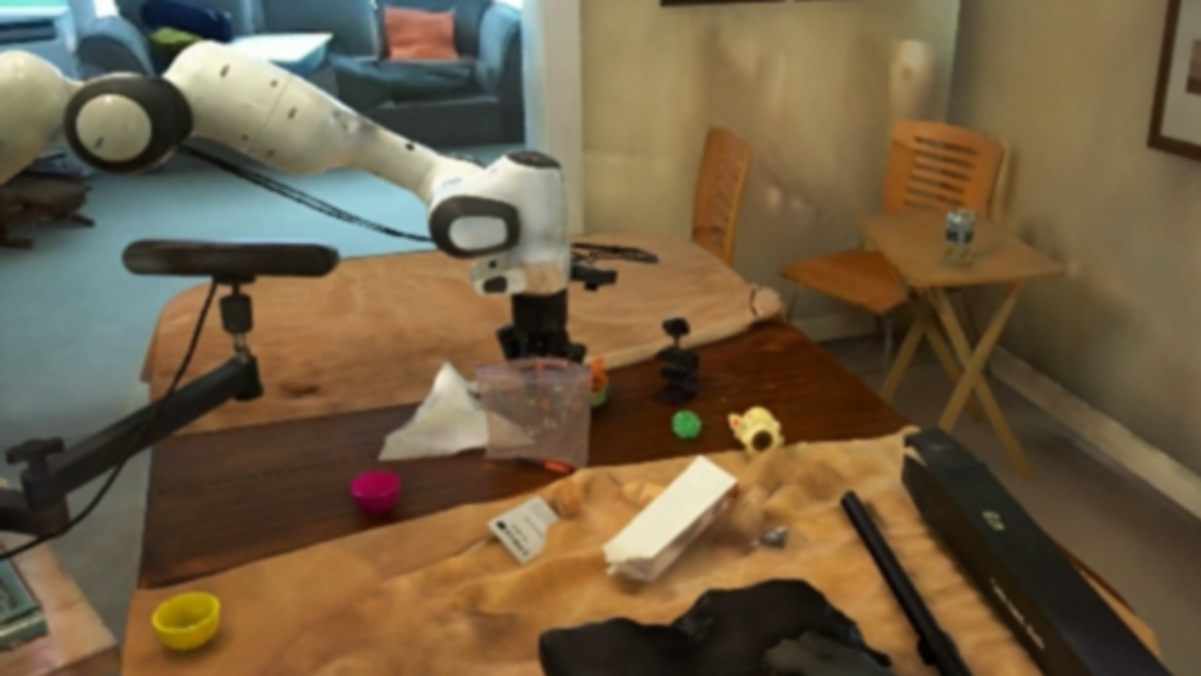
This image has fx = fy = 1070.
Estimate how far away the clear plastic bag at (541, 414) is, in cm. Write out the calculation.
Real span ≈ 13.2 cm
Edge pixels: (486, 414), (589, 414)
Span in the image = 589 - 486 = 103 px
Depth = focal length · real span / span in the image = 1070 · 13.2 / 103 = 137.1 cm
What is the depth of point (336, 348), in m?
1.720
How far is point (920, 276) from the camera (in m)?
2.481
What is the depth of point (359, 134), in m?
1.328
